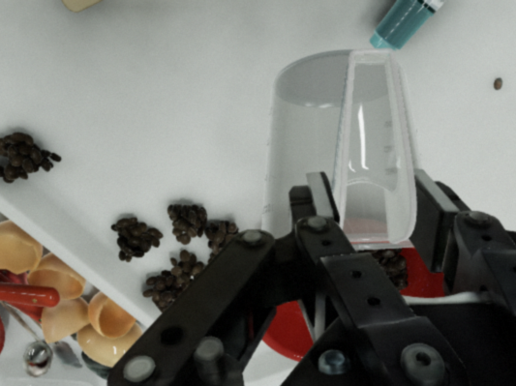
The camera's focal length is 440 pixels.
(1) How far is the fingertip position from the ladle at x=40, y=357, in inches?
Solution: 17.4
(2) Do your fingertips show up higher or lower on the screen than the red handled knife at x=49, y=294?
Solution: Higher
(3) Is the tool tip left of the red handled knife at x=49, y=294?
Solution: No
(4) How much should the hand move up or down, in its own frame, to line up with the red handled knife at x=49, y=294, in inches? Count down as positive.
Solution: 5.9
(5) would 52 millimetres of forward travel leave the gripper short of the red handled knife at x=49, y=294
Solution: Yes
